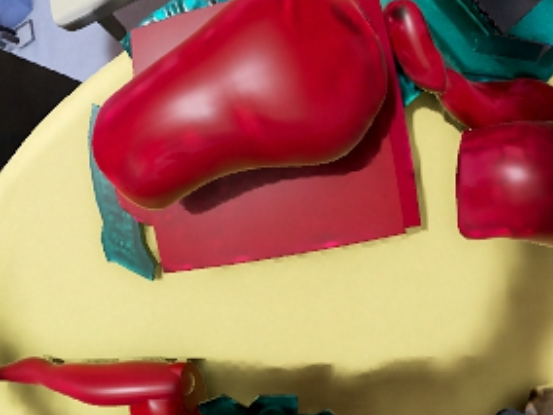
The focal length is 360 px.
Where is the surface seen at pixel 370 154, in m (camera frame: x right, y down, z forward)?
(0.038, -0.021, 0.139)

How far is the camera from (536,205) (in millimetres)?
130

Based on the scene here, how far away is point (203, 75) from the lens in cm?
10.1

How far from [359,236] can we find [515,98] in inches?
4.41

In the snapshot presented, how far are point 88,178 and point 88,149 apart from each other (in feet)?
0.061

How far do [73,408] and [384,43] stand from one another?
0.308m

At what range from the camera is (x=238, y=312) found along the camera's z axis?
0.646 feet

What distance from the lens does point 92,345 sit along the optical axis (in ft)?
0.678

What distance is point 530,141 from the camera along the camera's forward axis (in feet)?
0.432

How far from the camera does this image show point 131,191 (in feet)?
0.376

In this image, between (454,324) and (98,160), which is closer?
(98,160)

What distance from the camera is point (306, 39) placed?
9.7 centimetres

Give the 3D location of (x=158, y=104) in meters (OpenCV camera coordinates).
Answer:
(-0.036, -0.031, 0.103)

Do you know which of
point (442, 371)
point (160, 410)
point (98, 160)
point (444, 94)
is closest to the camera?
point (98, 160)

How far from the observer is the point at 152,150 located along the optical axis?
0.352 ft

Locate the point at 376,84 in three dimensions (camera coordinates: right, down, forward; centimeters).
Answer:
(3.3, -4.0, 11.1)

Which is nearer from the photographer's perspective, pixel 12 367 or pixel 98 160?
pixel 98 160

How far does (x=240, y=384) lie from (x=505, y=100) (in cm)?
21.9

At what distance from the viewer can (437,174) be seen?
0.182 m

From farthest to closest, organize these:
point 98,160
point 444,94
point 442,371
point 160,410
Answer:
point 442,371, point 160,410, point 444,94, point 98,160

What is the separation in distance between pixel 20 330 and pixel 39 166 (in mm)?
123

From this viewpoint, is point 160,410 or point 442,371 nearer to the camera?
point 160,410

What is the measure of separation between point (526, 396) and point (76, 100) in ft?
1.195
